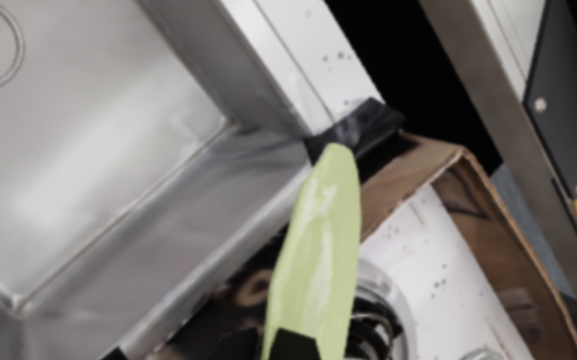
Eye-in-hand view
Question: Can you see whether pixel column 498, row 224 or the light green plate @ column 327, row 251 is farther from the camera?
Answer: pixel column 498, row 224

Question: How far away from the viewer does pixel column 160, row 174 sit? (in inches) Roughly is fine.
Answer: 11 in

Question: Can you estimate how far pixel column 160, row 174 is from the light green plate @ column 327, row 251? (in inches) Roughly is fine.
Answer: 5 in

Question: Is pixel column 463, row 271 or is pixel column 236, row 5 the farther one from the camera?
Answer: pixel column 463, row 271

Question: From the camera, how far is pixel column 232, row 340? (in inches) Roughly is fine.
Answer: 5 in

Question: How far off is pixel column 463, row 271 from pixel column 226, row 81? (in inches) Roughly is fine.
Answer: 6 in

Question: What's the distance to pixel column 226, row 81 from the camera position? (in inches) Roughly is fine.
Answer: 11 in

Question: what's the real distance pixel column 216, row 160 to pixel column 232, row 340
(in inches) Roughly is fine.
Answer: 7 in

